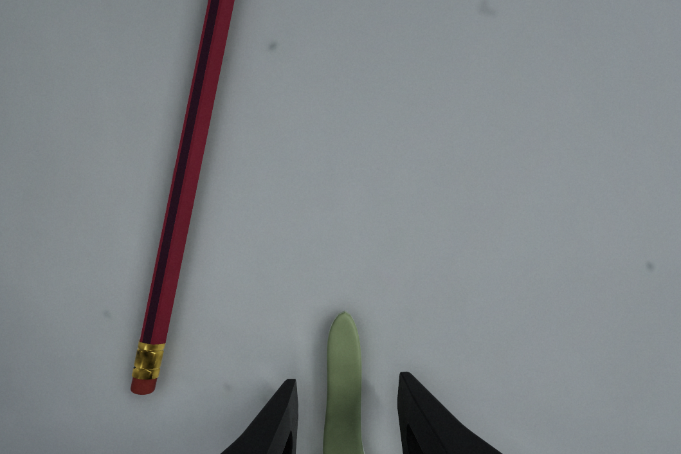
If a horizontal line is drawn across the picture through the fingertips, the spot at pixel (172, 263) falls above it.
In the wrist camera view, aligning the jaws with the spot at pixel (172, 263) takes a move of 5.6 cm to the left and 3.5 cm up.
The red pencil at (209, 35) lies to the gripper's left.
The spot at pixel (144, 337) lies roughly 6.7 cm from the fingertips.
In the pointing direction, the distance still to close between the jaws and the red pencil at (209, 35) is 5.1 cm.
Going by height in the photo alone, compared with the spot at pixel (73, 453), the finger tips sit higher.
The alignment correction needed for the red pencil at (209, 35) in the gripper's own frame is 4.2 cm to the left and 10.1 cm up.
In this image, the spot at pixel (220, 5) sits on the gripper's left.
